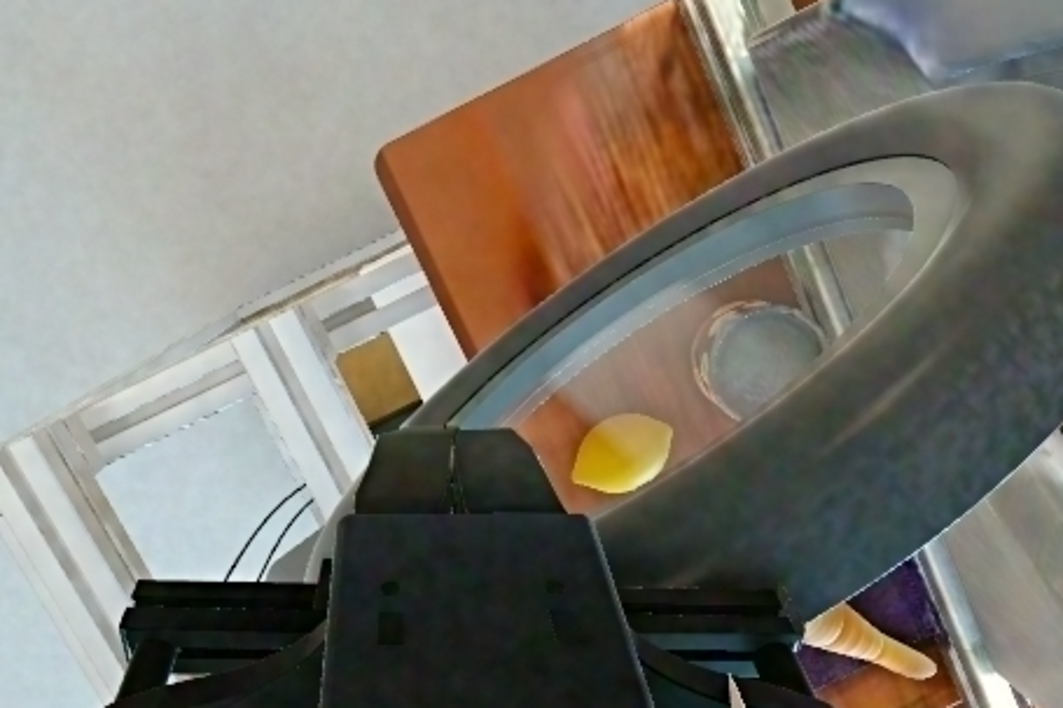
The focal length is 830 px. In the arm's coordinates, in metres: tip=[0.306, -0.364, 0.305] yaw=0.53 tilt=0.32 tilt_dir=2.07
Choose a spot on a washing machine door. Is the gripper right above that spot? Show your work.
Washing machine door: pixel (853, 330)
Spot straight below the gripper: (434, 292)
Error right in the image ~ 0.080 m
Error up in the image ~ 0.027 m (as if seen from straight overhead; perspective puts the point's pixel below the landing spot)
Image right, in the arm's axes = (cos(yaw), sin(yaw)) = (cos(0.53), sin(0.53)) = (0.863, 0.506)
Image up, in the arm's axes = (-sin(yaw), cos(yaw)) = (-0.506, 0.863)
Move = error right * image right + error up * image up = 0.080 * (0.863, 0.506) + 0.027 * (-0.506, 0.863) = (0.055, 0.064) m
Target = tip + move = (0.306, -0.364) + (0.055, 0.064) = (0.361, -0.300) m
Distance to move = sqrt(0.055**2 + 0.064**2) = 0.084 m
Lined up (within 0.02 m)? 0.084 >= 0.02, so no
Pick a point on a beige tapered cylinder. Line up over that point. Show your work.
Beige tapered cylinder: pixel (863, 636)
Spot straight below the gripper: (434, 292)
Error right in the image ~ 0.240 m
Error up in the image ~ -0.188 m
Image right, in the arm's axes = (cos(yaw), sin(yaw)) = (cos(0.53), sin(0.53)) = (0.863, 0.506)
Image up, in the arm's axes = (-sin(yaw), cos(yaw)) = (-0.506, 0.863)
Move = error right * image right + error up * image up = 0.240 * (0.863, 0.506) + (-0.188) * (-0.506, 0.863) = (0.302, -0.041) m
Target = tip + move = (0.306, -0.364) + (0.302, -0.041) = (0.608, -0.405) m
Distance to move = sqrt(0.302**2 + (-0.041)**2) = 0.305 m
Lined up before the move (within 0.02 m)? 0.305 >= 0.02, so no
